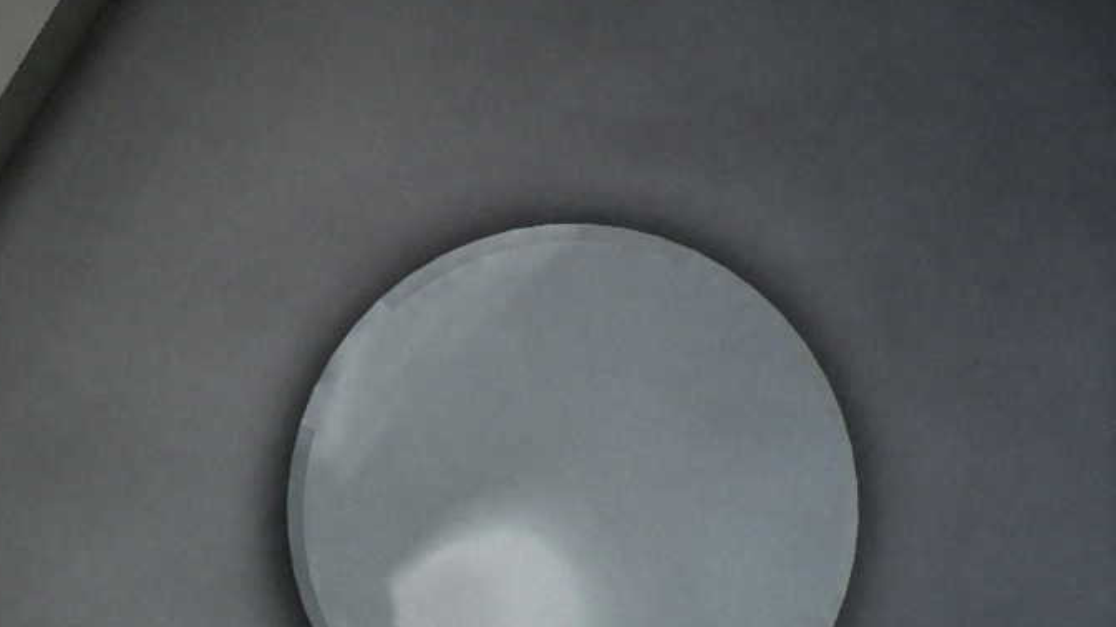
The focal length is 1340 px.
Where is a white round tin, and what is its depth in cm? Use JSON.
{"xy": [675, 498], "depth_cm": 14.8}
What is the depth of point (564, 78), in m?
0.164
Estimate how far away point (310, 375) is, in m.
0.163
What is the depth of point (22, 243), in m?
0.163
